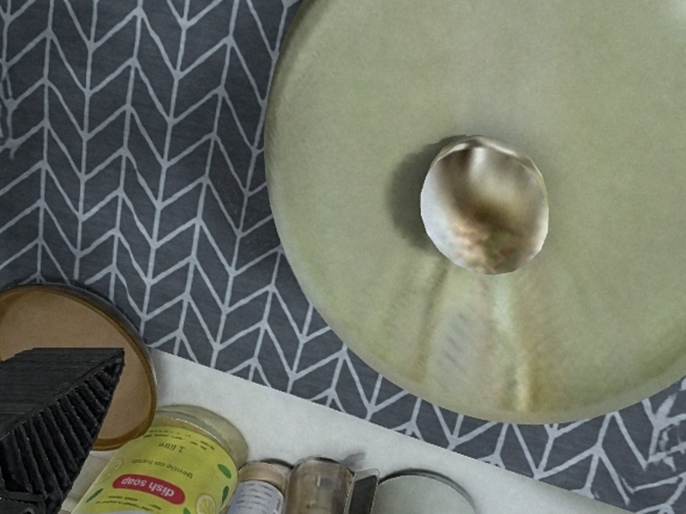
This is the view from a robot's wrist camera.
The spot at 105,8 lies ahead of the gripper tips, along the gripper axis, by 20.3 centimeters.
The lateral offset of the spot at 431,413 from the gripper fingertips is 9.3 centimeters to the right.
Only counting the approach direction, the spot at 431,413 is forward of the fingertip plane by 26.4 centimeters.
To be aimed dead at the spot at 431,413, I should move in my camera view down.
